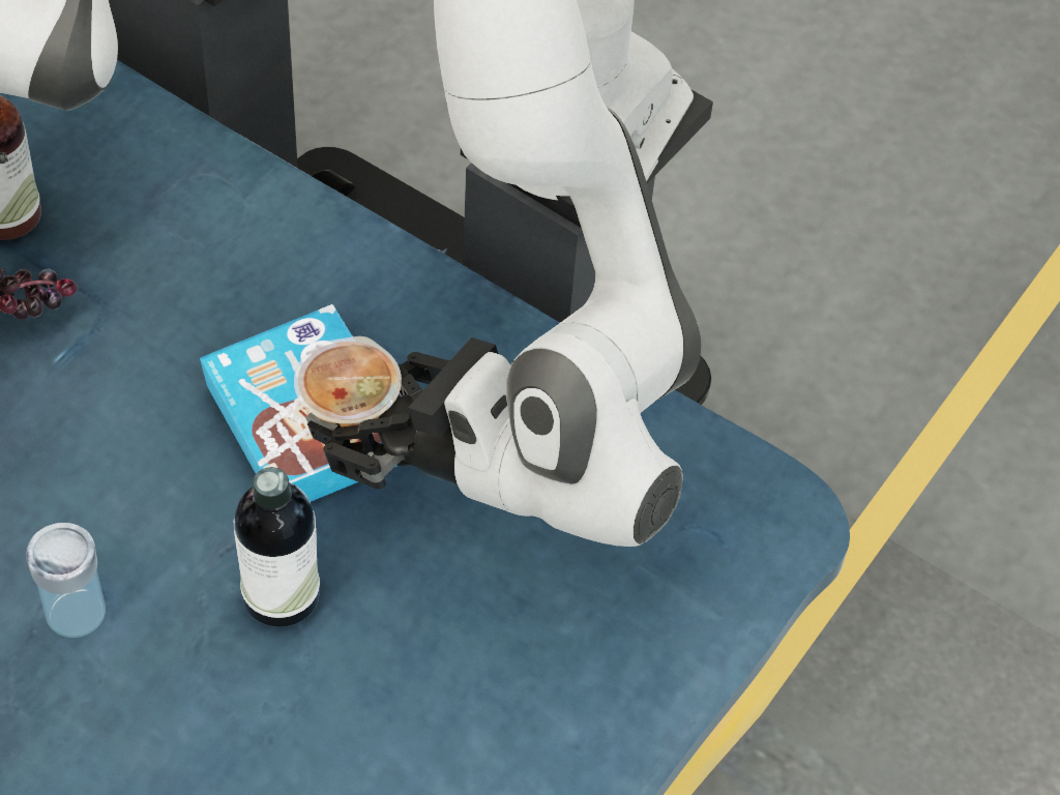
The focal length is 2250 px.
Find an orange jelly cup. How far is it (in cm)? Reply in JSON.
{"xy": [339, 391], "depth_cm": 191.3}
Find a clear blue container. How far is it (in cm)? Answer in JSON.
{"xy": [88, 605], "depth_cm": 190.4}
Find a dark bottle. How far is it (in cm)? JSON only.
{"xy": [276, 538], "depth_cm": 183.8}
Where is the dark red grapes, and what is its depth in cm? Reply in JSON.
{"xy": [20, 311], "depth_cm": 207.1}
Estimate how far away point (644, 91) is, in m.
2.204
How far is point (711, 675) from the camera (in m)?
1.945
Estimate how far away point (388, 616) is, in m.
1.964
